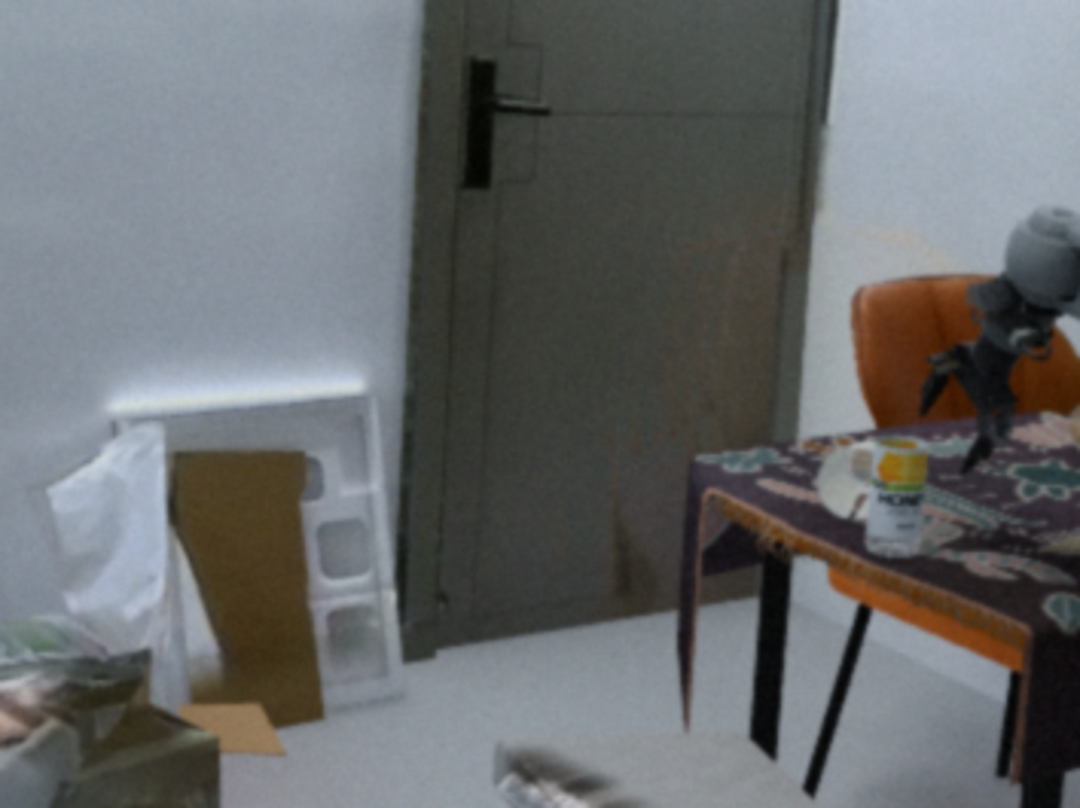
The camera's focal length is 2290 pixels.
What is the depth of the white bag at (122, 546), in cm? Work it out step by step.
Real span ≈ 17.7 cm
Edges: (46, 549), (167, 545)
Span in pixels = √((167 - 46)² + (549 - 545)²) = 121 px
Distance from the camera = focal length × real span / span in pixels = 2290 × 17.7 / 121 = 335.0 cm
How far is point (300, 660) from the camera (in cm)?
366.7
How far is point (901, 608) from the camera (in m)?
3.191
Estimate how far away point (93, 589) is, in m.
3.348
